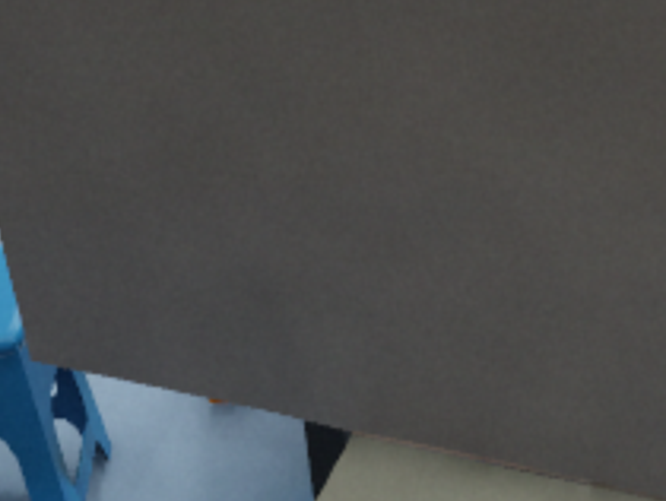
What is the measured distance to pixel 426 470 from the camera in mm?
2290

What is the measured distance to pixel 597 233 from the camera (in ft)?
6.700

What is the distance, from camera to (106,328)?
241.6 centimetres

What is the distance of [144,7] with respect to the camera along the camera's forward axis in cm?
209.1

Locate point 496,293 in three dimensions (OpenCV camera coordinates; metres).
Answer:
(0.171, 0.045, 2.140)

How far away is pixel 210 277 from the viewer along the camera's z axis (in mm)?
2293

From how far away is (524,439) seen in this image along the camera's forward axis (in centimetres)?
225.0

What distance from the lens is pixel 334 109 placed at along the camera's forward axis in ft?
6.809

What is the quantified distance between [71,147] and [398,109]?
410mm

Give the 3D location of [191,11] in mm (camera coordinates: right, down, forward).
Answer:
(-141, -239, 2069)

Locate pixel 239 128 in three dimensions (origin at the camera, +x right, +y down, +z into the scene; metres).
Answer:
(-0.097, -0.126, 2.141)

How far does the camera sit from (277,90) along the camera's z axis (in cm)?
208.9

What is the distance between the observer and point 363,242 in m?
2.168
